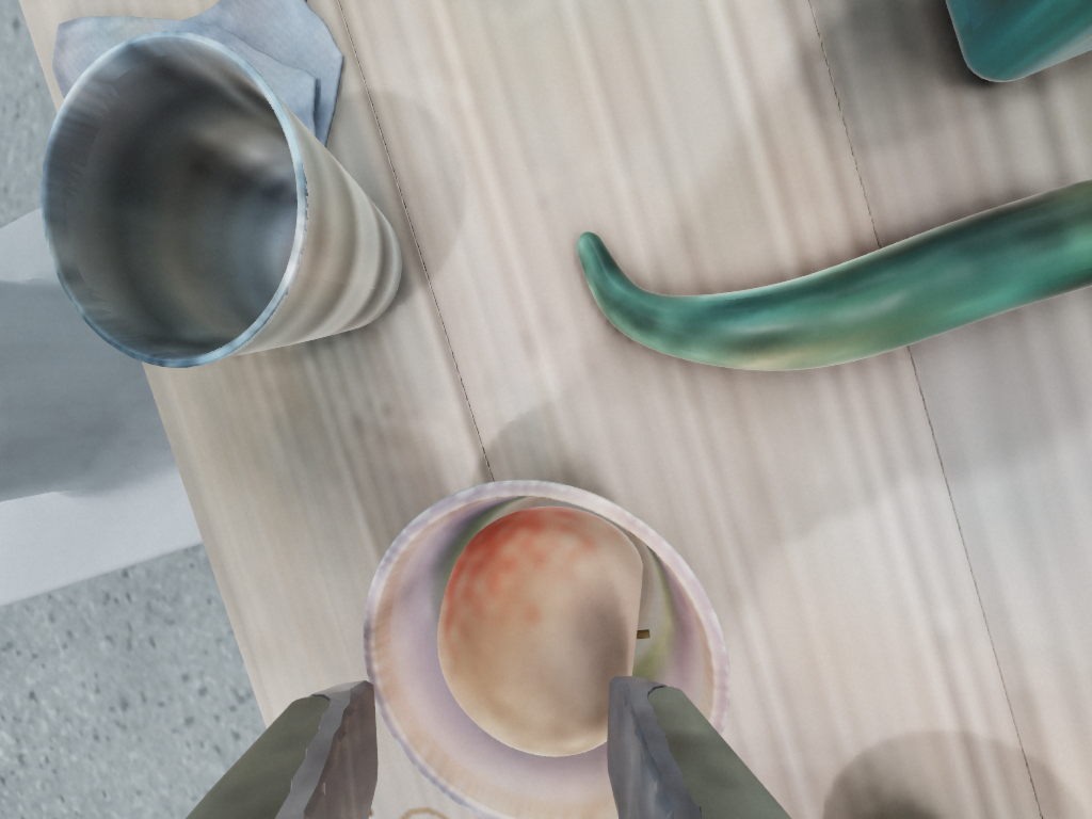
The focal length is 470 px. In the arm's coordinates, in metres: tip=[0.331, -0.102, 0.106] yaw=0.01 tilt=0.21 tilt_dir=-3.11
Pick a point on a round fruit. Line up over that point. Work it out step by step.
Round fruit: at (517, 651)
Spot straight below the gripper: (513, 693)
Offset right in the picture ≈ 0.001 m
Offset up in the picture ≈ 0.010 m
Picture right, in the arm's axes = (cos(yaw), sin(yaw)) = (cos(0.01), sin(0.01)) = (1.000, 0.010)
Picture up, in the arm's axes = (-sin(yaw), cos(yaw)) = (-0.010, 1.000)
Move = offset right × picture right + offset up × picture up = 0.001 × (1.000, 0.010) + 0.010 × (-0.010, 1.000) = (0.001, 0.010) m
New position = tip + move = (0.331, -0.102) + (0.001, 0.010) = (0.332, -0.092) m
Distance to move = √(0.001² + 0.010²) = 0.010 m
Already lined up (within 0.02 m)? 0.010 < 0.02, so yes
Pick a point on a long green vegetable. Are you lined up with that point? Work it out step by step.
Long green vegetable: at (990, 282)
Spot straight below the gripper: (513, 693)
Offset right in the picture ≈ 0.116 m
Offset up in the picture ≈ 0.099 m
Picture right, in the arm's axes = (cos(yaw), sin(yaw)) = (cos(0.01), sin(0.01)) = (1.000, 0.010)
Picture up, in the arm's axes = (-sin(yaw), cos(yaw)) = (-0.010, 1.000)
Move = offset right × picture right + offset up × picture up = 0.116 × (1.000, 0.010) + 0.099 × (-0.010, 1.000) = (0.115, 0.100) m
New position = tip + move = (0.331, -0.102) + (0.115, 0.100) = (0.446, -0.002) m
Distance to move = √(0.115² + 0.100²) = 0.152 m
Lined up (within 0.02 m)? 0.152 ≥ 0.02, so no
